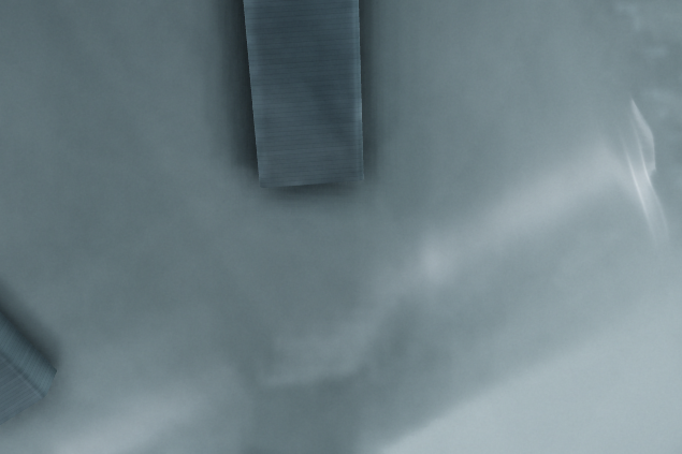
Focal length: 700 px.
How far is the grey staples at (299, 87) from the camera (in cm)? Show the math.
Physical size ≈ 1.3 cm
Endpoints: (251, 89), (360, 85)
Apparent size = sqrt((360 - 251)^2 + (89 - 85)^2) = 109 px
Distance = focal length * physical size / apparent size = 700 * 1.3 / 109 = 8.3 cm
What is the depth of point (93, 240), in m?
0.093
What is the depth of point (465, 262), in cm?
9.9
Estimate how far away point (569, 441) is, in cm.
11.3
